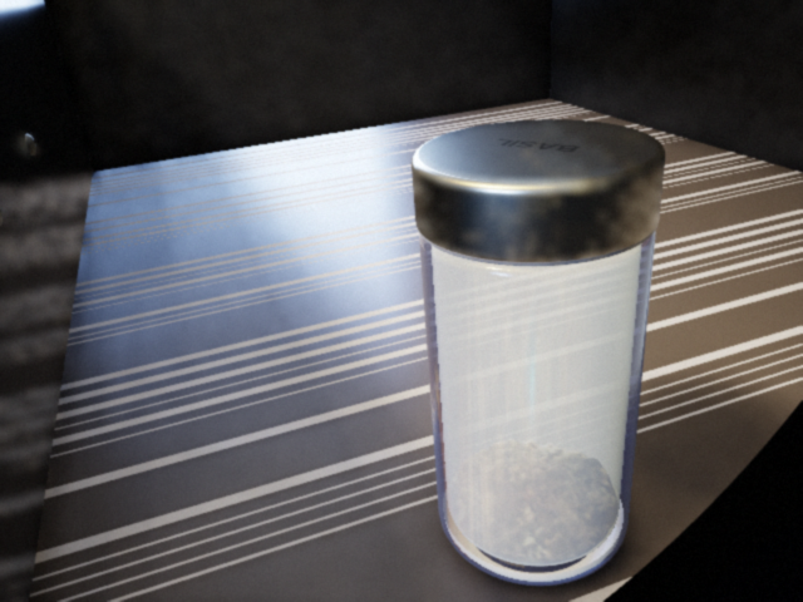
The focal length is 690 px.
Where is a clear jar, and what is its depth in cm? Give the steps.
Pixel: (498, 428)
Edges: (431, 410), (638, 408)
Apparent size = √((638 - 431)² + (410 - 408)²) = 207 px
Actual size ≈ 4.0 cm
Depth = focal length × actual size / apparent size = 690 × 4.0 / 207 = 13.3 cm
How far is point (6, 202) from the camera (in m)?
0.225
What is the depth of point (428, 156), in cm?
12.5
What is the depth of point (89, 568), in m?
0.165
